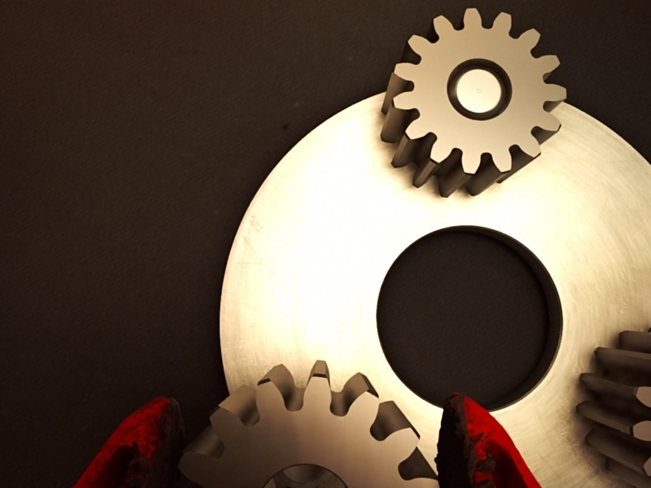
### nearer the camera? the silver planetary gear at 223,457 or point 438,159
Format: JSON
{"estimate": "silver planetary gear at 223,457"}

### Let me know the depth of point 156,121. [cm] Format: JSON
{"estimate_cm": 15.7}

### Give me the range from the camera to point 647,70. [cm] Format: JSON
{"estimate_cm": 15.9}

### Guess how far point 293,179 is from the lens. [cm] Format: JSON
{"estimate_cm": 14.6}

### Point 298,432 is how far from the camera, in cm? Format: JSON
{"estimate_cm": 7.9}

